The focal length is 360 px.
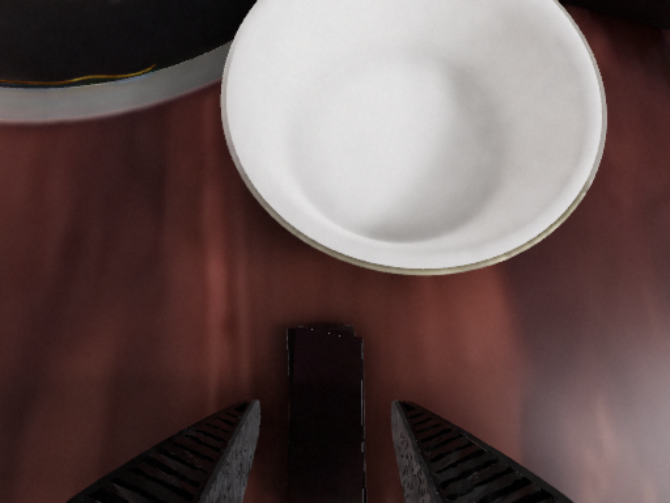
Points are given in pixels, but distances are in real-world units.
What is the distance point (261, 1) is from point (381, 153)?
0.063 m

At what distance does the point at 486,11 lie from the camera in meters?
0.121

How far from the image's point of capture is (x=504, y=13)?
11.8 centimetres

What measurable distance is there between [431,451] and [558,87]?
0.111 m

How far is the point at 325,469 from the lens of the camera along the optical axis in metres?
0.112

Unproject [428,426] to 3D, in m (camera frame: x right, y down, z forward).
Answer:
(0.023, 0.043, 0.090)

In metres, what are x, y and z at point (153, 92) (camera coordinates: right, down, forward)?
(-0.075, -0.066, 0.148)

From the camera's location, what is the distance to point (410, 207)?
0.435 feet

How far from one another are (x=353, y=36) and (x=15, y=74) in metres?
0.143

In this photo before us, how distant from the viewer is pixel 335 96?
0.463 feet

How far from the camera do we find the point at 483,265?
3.66 inches

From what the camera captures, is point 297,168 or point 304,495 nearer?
point 304,495

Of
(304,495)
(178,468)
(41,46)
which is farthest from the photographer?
(41,46)

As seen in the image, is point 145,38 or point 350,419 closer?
point 350,419

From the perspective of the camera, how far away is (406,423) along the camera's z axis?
9.1 centimetres

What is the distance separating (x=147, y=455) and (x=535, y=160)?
0.134m

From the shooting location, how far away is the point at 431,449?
8.2 centimetres
